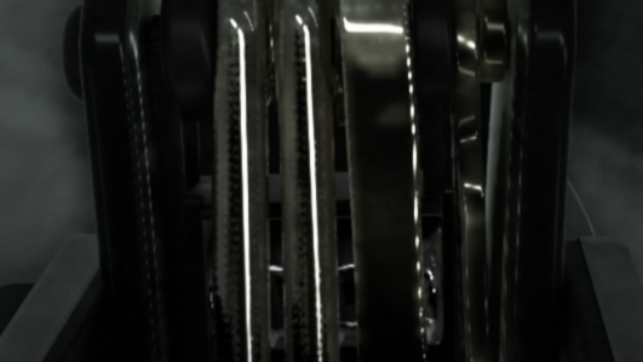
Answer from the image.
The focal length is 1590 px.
- Tell me how far into the scene point (230, 352) sits, measured from the camera.
- Roughly 0.138 m
- Compare point (583, 65) with point (333, 339): which one is closer to the camera?
- Point (333, 339)
- Work out how far point (583, 65) is from point (18, 80).
- Roughly 0.058 m
- Give me the depth of point (18, 80).
- Roughly 0.165 m
- Depth estimate for point (540, 55), please.
- Roughly 0.135 m
- Depth to point (506, 279), please.
- Roughly 0.140 m
- What's the 3D distance point (621, 356) to point (230, 352)?
- Roughly 0.034 m
